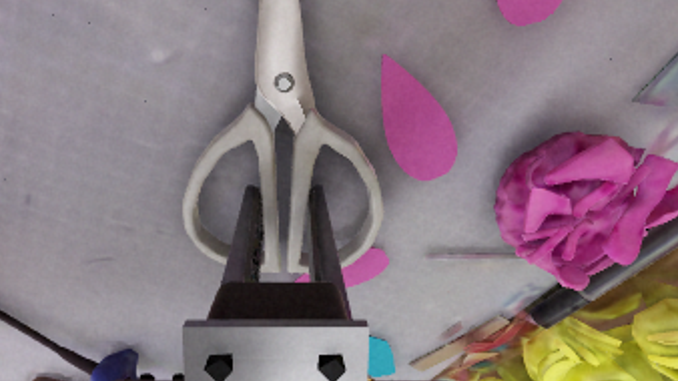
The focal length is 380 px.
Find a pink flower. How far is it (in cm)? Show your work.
Location: (546, 199)
Edge pixels: (525, 258), (635, 148)
Size in pixels = √((635 − 525)² + (258 − 148)²) = 156 px
Physical size ≈ 5.8 cm
Distance from the camera = focal length × physical size / size in pixels = 380 × 5.8 / 156 = 14.1 cm
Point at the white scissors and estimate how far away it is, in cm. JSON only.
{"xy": [289, 73], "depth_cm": 13.4}
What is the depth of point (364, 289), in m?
0.22
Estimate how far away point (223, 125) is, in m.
0.16
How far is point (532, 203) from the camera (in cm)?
14.8
